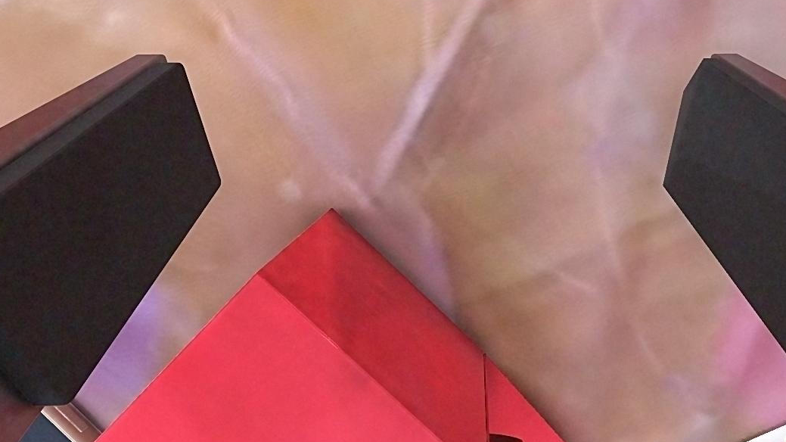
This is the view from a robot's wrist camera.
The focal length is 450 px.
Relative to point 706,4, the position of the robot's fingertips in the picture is lower.
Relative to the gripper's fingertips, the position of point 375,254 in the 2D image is lower.
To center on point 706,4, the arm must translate right.
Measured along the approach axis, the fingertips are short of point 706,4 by 7.1 cm.
